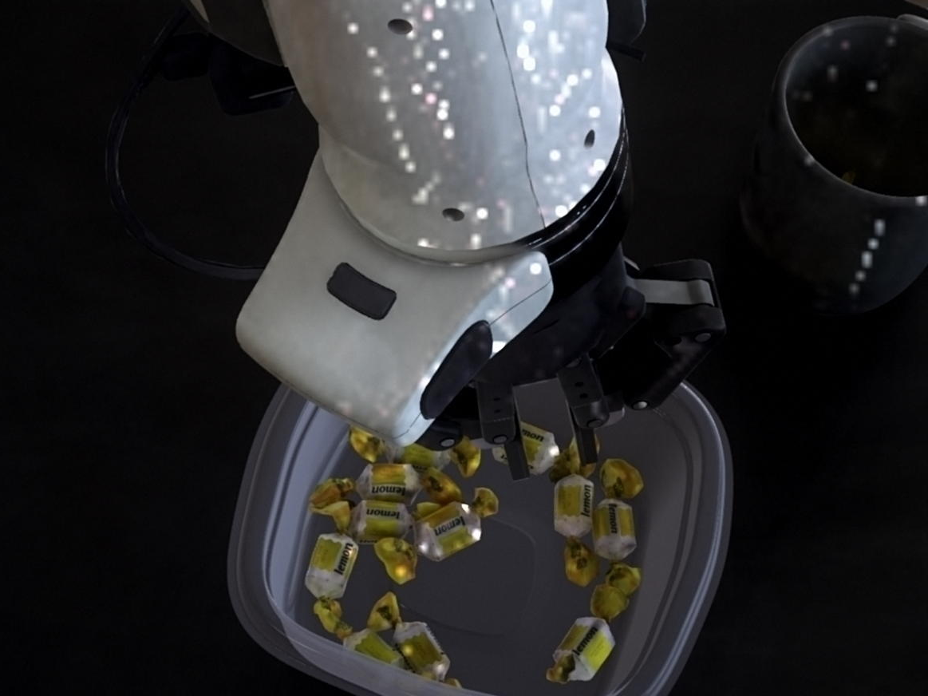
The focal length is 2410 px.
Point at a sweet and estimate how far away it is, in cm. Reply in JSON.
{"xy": [579, 571], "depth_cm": 92.5}
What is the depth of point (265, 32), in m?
0.662
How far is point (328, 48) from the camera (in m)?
0.606
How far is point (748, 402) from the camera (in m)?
0.980
